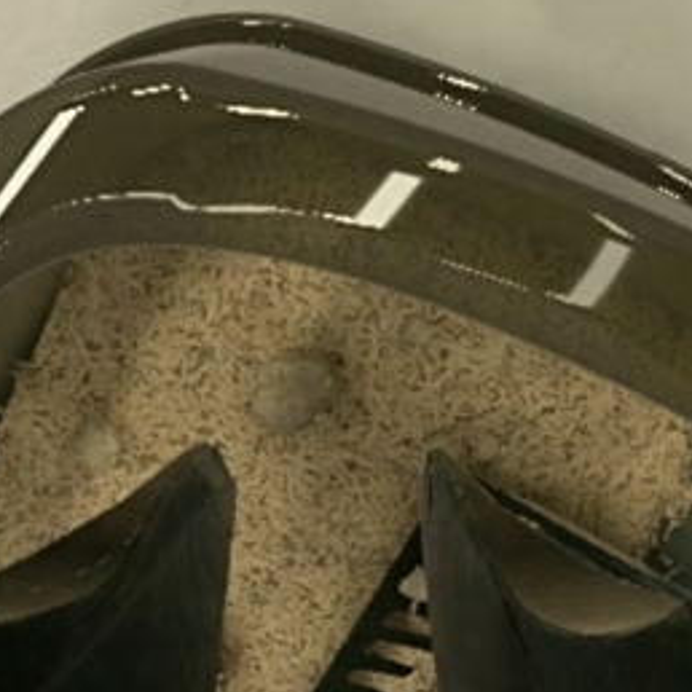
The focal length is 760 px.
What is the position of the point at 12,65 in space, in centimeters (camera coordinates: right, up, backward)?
(-10.6, 9.0, -21.5)

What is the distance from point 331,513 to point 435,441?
0.04 metres

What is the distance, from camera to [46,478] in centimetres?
19.6

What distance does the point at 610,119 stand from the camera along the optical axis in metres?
0.20

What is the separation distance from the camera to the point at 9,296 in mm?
175

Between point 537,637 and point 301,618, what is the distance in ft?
0.52

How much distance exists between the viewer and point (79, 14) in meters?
0.21

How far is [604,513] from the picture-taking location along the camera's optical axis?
203 millimetres

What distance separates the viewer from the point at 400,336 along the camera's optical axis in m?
0.19

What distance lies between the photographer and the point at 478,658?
94 mm

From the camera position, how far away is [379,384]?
0.20m

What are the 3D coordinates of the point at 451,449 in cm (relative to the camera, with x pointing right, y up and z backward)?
(2.8, -2.8, -20.0)

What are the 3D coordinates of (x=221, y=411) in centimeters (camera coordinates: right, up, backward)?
(-3.3, -1.8, -20.0)

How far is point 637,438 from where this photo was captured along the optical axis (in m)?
0.20
